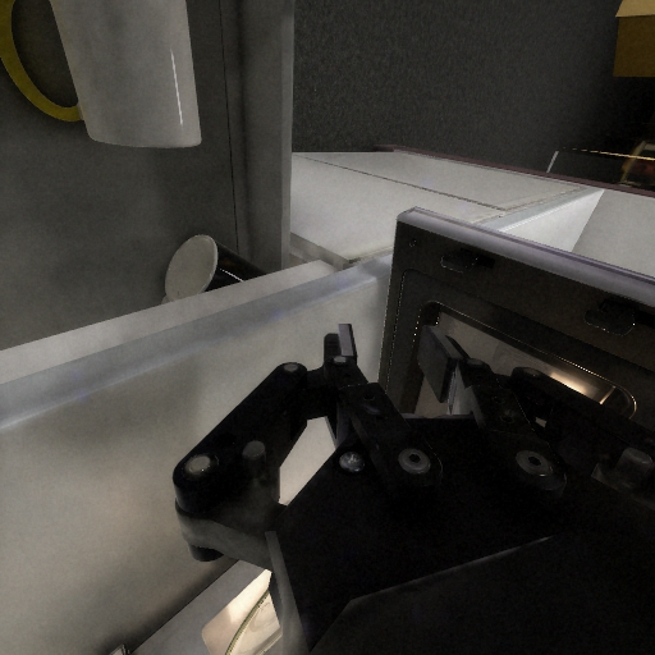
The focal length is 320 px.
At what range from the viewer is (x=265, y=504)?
7.5 centimetres

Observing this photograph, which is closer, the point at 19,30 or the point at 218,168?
the point at 19,30

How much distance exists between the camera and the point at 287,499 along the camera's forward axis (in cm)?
40.9

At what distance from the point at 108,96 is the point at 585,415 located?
1.023ft

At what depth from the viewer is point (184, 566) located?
12.33 inches

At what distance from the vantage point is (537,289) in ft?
0.687

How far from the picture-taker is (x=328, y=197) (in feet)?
1.940

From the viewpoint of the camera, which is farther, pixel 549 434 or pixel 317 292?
pixel 317 292

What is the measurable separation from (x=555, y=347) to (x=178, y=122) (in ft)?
1.034

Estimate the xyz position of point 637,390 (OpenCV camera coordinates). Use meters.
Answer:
(0.188, 0.038, 0.195)

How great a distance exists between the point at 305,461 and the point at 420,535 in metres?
0.355

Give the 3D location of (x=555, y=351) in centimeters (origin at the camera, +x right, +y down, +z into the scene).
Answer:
(15.6, 1.6, 22.0)

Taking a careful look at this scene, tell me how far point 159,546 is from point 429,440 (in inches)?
11.57

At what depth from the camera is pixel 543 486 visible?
6.4 centimetres

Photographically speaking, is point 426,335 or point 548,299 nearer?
point 426,335

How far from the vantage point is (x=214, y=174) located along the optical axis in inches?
13.92

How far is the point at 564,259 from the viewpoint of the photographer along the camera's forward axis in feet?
0.683
